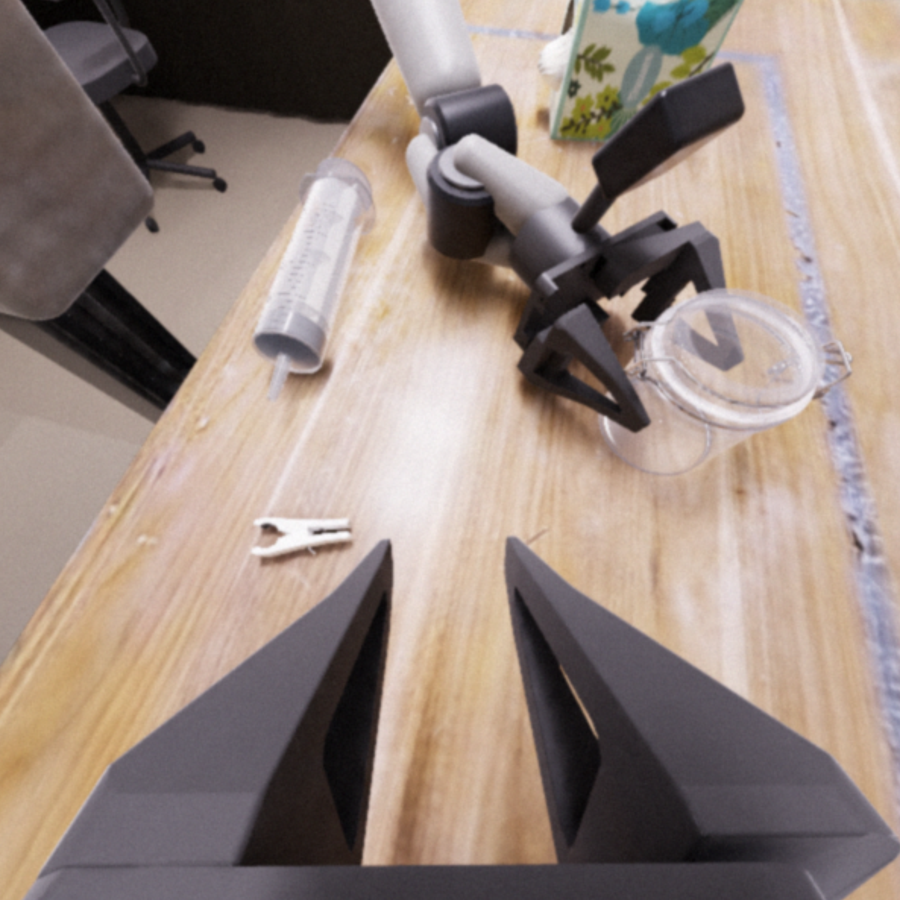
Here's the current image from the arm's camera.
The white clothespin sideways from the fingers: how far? 0.09 m to the left.
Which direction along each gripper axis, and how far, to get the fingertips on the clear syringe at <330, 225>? 0.08 m to the left / 0.11 m up / 0.24 m forward.
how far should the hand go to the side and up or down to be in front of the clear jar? 0.12 m to the right / 0.04 m up.
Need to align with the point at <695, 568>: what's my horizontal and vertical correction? 0.15 m to the right / 0.08 m down.
